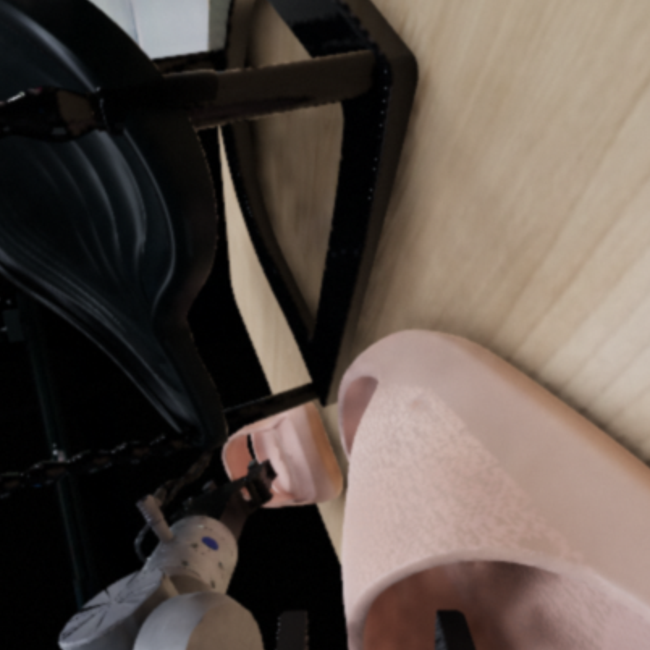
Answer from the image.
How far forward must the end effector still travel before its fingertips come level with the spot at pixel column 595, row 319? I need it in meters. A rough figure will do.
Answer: 0.01
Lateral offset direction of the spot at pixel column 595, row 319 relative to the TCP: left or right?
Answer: right
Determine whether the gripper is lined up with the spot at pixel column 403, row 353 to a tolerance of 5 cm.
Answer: No
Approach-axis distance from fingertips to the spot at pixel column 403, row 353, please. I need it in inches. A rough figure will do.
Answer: 3
